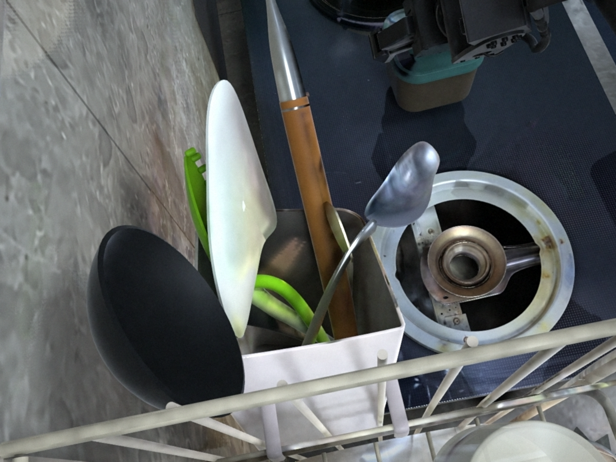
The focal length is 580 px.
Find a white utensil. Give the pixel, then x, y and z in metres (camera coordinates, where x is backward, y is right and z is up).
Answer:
[239, 169], at (-0.293, -0.034, 0.031)

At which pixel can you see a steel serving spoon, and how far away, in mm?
[406,184], 337 mm

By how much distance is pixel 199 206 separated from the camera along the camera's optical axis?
0.32m

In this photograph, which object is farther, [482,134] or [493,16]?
[482,134]

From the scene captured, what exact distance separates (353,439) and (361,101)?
19.85 inches

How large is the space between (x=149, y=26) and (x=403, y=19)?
0.753ft

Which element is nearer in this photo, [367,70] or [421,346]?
[421,346]

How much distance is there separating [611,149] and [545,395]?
47.9cm

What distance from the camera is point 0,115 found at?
8.28 inches

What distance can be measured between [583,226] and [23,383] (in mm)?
583

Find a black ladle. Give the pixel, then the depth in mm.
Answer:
(185, 345), 242 mm

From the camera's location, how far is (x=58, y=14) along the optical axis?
0.941 feet

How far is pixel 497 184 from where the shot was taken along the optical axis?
2.122 feet

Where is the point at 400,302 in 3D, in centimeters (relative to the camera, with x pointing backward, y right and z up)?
(-61.7, 9.7, -7.6)

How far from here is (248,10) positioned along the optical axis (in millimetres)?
804

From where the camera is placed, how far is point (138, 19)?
44.6 cm

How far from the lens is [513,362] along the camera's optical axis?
22.58 inches

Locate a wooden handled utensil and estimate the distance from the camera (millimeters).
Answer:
(315,205), 309 millimeters

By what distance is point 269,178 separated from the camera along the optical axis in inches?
27.17

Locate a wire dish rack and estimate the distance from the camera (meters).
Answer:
(33, 442), 0.159 meters

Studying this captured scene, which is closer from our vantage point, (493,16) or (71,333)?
(71,333)

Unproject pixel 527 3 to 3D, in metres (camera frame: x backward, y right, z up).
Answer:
(-0.376, 0.142, 0.147)
